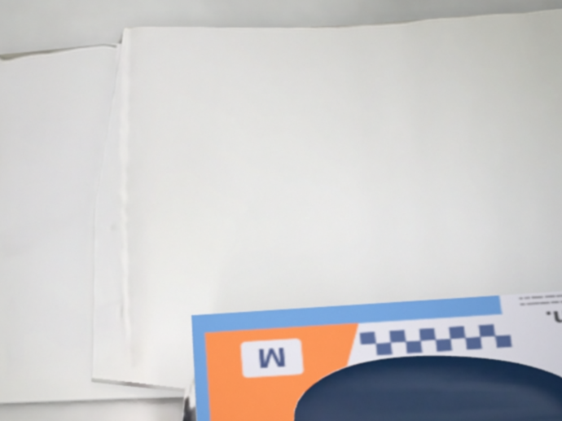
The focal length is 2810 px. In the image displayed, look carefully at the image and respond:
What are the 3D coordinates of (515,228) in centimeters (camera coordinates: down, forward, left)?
(0.8, 123.9, -10.3)

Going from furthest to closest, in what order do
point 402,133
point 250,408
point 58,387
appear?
point 402,133, point 58,387, point 250,408

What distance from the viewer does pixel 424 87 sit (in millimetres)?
1296

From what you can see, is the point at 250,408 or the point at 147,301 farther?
the point at 147,301

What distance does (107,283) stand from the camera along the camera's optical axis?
1.222 metres

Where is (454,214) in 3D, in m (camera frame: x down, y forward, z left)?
(0.002, 1.245, -0.077)

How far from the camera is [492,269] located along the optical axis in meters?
1.224

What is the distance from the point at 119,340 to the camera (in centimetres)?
120.2

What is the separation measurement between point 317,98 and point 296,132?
2.3 centimetres

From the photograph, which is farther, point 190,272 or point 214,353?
point 190,272

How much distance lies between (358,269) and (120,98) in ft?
0.491

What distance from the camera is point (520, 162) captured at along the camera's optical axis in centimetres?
126.4

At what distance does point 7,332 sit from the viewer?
1.209 metres

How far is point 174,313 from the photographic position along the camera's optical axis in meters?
1.211

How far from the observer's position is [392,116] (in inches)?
50.57

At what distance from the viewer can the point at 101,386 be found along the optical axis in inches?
46.81

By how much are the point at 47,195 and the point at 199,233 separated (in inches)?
2.93

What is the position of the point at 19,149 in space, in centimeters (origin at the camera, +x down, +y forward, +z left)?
(-2.8, 128.1, 11.9)

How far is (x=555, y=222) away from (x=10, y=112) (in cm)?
25.7

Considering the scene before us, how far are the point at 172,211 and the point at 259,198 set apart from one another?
39 millimetres

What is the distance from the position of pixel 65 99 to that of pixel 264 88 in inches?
3.63

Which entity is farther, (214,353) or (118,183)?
(118,183)

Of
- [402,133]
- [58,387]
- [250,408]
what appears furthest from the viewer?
[402,133]
